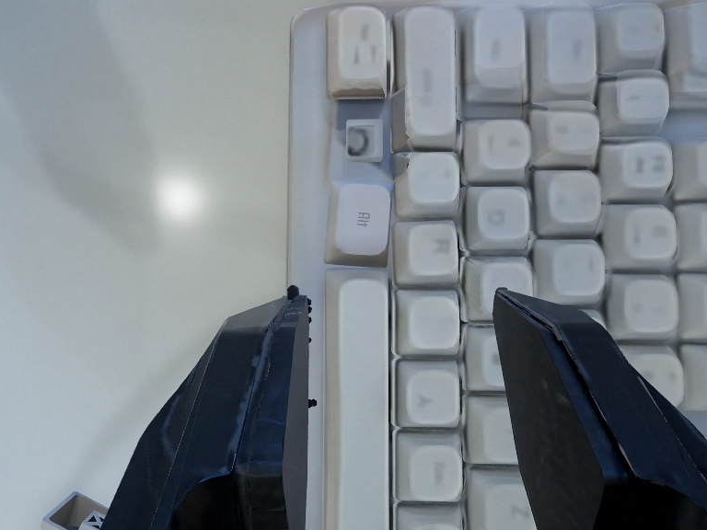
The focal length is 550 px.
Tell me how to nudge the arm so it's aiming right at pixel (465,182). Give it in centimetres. right: 2.3, then up: 0.4
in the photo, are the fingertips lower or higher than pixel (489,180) Lower
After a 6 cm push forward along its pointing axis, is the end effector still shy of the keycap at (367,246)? No
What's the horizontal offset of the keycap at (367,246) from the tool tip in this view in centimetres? left: 0.4
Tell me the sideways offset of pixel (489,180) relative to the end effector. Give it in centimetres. right: 2.9
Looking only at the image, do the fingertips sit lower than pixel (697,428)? No
